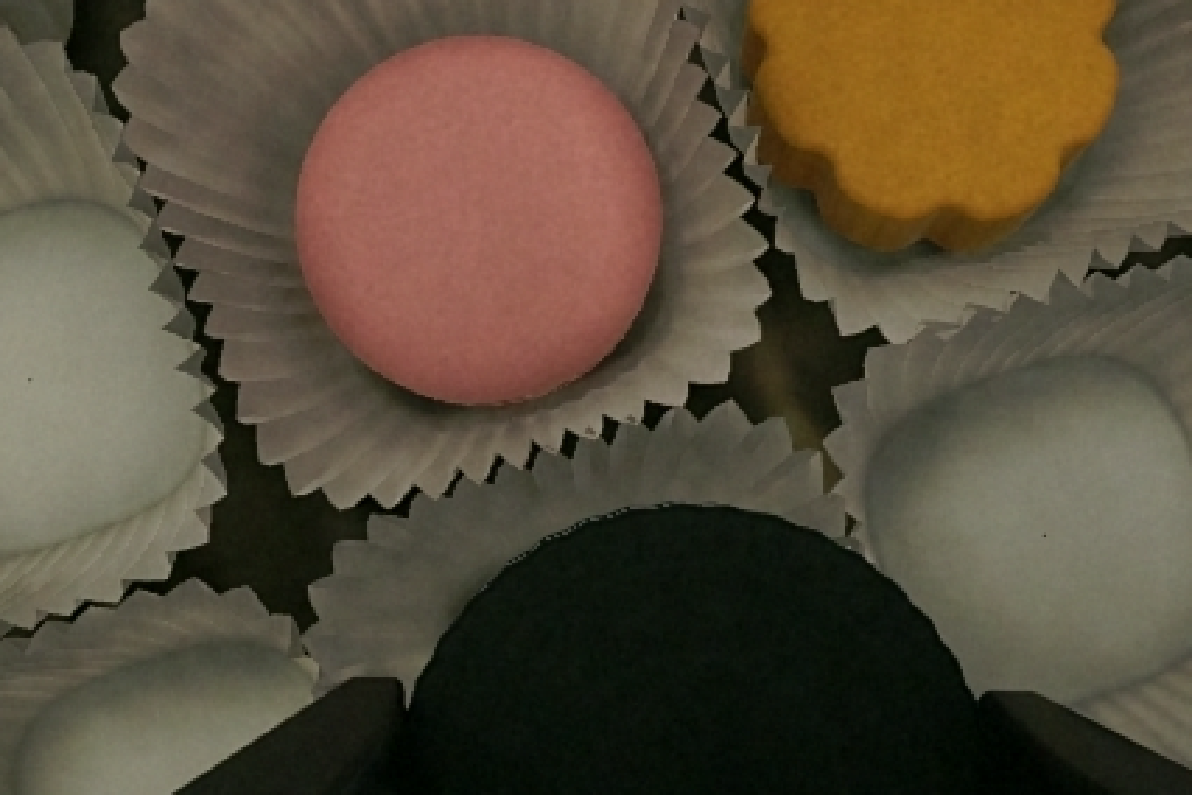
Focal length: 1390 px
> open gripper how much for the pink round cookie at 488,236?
around 4.0cm
